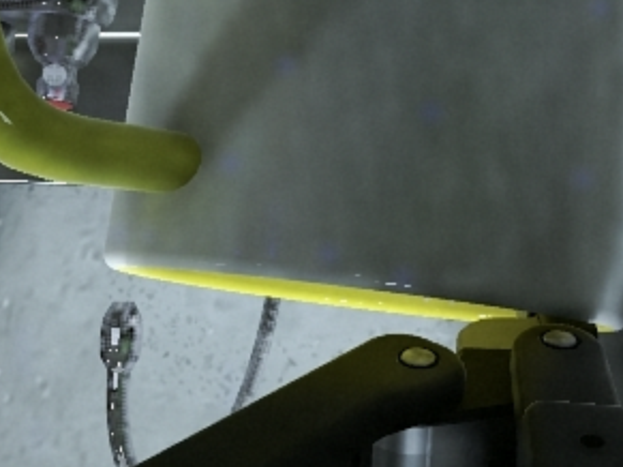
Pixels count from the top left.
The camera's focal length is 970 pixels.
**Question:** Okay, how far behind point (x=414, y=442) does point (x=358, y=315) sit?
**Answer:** 45.8 cm

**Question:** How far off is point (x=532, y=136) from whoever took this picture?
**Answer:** 12.1 cm

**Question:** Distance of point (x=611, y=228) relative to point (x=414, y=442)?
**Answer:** 4.1 cm

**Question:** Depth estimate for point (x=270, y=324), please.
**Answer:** 48.3 cm

